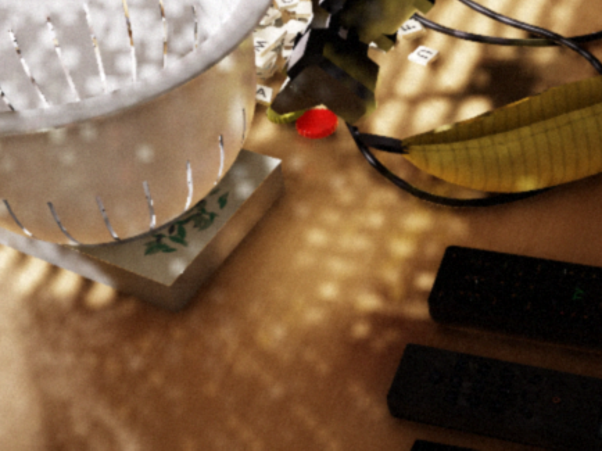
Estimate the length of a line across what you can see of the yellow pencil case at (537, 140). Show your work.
True span ~ 6.2 cm
Opposite edges: (527, 98), (548, 187)
Span in the image = sqrt((548 - 527)**2 + (187 - 98)**2) = 91 px
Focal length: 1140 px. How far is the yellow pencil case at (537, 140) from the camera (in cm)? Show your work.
Distance = focal length * true span / span in the image = 1140 * 6.2 / 91 = 77.7 cm
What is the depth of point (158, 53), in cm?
83.7
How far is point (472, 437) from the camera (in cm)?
63.7
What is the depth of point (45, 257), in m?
0.780
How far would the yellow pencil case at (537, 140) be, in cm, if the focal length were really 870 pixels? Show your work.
Distance = focal length * true span / span in the image = 870 * 6.2 / 91 = 59.3 cm
